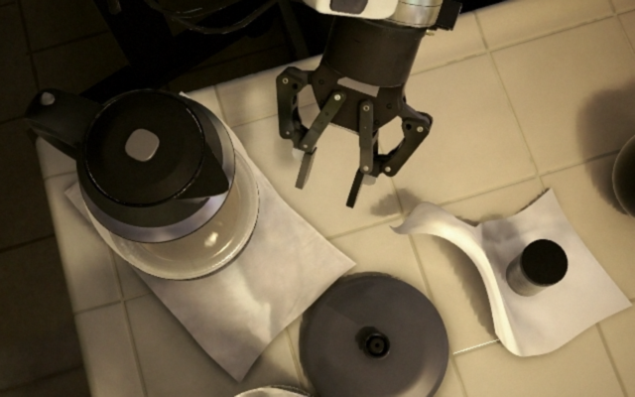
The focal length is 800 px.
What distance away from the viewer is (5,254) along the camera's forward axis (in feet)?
5.930

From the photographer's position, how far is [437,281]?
0.832 metres

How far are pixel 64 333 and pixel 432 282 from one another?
45.84 inches

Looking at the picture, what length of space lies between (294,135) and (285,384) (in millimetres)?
267

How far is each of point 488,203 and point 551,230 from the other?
7.1 cm

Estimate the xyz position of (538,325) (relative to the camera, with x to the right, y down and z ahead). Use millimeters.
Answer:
(226, 129, 814)

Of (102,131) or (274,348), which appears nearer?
(102,131)

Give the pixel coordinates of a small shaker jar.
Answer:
(513,282)

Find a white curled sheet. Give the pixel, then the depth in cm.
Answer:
(576, 310), 81.9 cm

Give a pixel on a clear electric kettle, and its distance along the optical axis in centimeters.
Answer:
(137, 150), 63.7 centimeters

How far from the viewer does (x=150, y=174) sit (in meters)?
0.635

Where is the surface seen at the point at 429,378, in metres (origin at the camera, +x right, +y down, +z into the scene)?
(0.110, 0.178, 0.787)

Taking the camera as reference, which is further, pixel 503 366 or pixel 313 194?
pixel 313 194

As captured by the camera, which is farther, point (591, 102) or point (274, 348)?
point (591, 102)

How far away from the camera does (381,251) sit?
842 mm

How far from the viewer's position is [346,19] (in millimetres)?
622

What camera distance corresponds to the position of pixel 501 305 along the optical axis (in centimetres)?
78.5

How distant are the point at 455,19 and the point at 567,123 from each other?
249mm

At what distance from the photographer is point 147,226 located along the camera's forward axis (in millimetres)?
658

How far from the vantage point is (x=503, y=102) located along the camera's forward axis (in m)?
0.885
